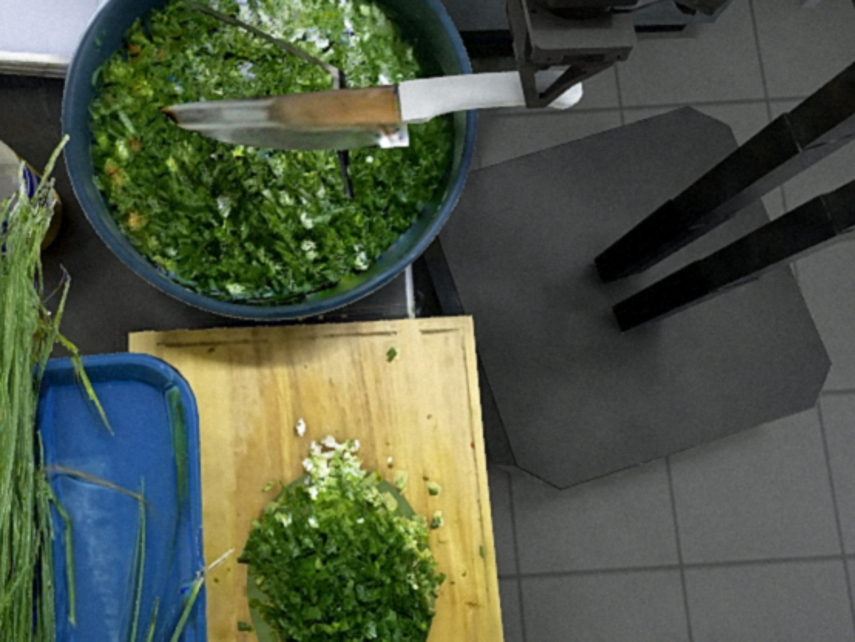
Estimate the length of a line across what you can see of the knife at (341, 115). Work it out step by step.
Real size ≈ 4.5 cm
Opposite edges: (339, 89), (345, 149)
Size in pixels = √((345 − 339)² + (149 − 89)²) = 60 px
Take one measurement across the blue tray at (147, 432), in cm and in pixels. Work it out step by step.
Real size ≈ 9.6 cm
Opposite edges: (63, 505), (201, 493)
Size in pixels = √((201 − 63)² + (505 − 493)²) = 139 px
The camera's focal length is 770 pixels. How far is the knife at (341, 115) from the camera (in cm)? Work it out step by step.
Depth = focal length × real size / size in pixels = 770 × 4.5 / 60 = 57.8 cm
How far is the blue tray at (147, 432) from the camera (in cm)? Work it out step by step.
Depth = focal length × real size / size in pixels = 770 × 9.6 / 139 = 53.2 cm
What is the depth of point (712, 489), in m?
1.590
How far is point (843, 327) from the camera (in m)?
1.648
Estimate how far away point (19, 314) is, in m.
0.503
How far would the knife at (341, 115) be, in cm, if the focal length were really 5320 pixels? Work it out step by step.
Depth = focal length × real size / size in pixels = 5320 × 4.5 / 60 = 399.0 cm
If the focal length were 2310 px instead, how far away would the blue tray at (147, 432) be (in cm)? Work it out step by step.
Depth = focal length × real size / size in pixels = 2310 × 9.6 / 139 = 159.5 cm
